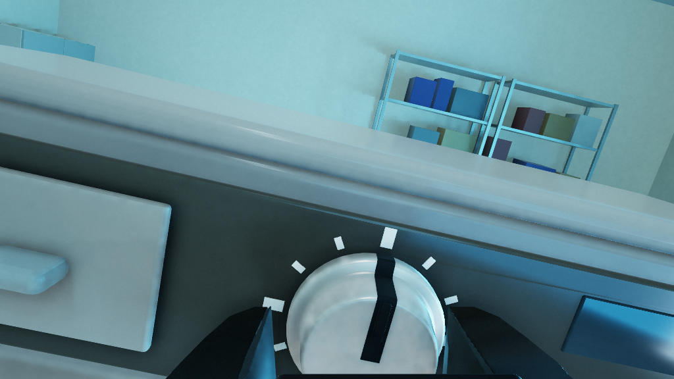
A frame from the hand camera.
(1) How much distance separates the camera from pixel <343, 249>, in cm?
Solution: 12.3 cm
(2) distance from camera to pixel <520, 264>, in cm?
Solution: 12.5 cm
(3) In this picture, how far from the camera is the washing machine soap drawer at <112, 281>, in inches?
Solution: 4.7 in
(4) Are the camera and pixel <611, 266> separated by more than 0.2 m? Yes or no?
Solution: no
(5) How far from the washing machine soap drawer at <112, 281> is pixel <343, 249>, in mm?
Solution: 71 mm
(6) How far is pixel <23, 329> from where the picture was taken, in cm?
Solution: 12.9 cm
